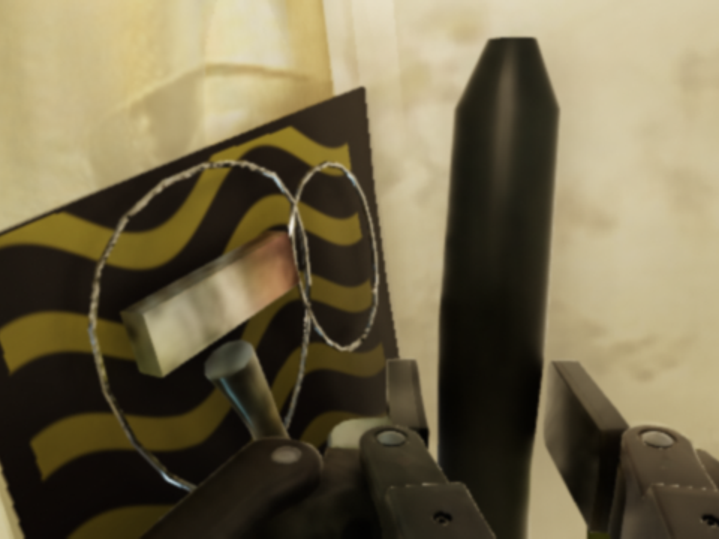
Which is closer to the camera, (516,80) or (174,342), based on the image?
(174,342)

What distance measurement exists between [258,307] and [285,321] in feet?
0.07

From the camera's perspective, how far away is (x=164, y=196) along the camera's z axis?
0.12m

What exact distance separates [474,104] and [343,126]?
34mm

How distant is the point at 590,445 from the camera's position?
0.14 m

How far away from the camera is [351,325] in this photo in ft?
0.56

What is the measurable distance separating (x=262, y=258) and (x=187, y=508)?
0.157 feet

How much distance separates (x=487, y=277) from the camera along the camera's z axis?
0.494 ft

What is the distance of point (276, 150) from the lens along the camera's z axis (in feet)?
0.48

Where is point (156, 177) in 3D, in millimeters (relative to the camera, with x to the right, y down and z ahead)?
(-35, -16, 120)

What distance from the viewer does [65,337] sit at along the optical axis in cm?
10.5

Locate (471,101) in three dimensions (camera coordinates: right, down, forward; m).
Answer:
(0.023, -0.035, 0.147)

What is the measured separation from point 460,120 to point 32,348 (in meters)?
0.10

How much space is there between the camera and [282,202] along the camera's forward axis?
150mm

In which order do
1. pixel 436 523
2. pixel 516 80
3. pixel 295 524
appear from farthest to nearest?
pixel 516 80 → pixel 295 524 → pixel 436 523

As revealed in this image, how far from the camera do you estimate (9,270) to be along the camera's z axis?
0.316 ft

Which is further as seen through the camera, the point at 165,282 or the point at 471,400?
the point at 471,400
